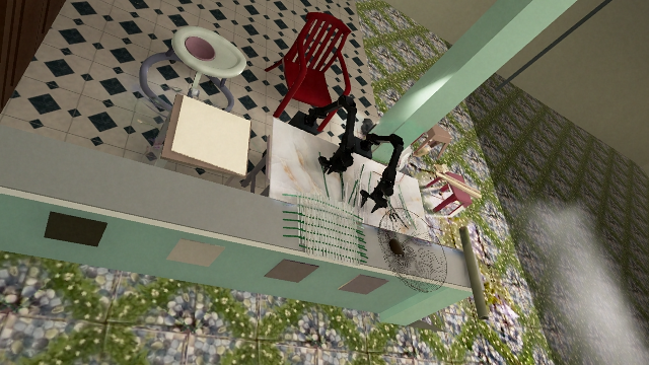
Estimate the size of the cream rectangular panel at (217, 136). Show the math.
Real size ≈ 40.0 cm
Edge pixels: (177, 123), (248, 147)
Size in the image = sqrt((248 - 177)^2 + (147 - 123)^2) = 75 px
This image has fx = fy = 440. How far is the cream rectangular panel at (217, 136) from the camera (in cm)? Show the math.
Distance = focal length * real size / size in the image = 440 * 40.0 / 75 = 234.7 cm
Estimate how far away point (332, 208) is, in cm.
235.8
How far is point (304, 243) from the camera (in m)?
2.127
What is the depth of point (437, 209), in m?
4.150
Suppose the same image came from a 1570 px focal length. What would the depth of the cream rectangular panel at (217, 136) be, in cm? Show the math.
Distance = focal length * real size / size in the image = 1570 * 40.0 / 75 = 837.3 cm
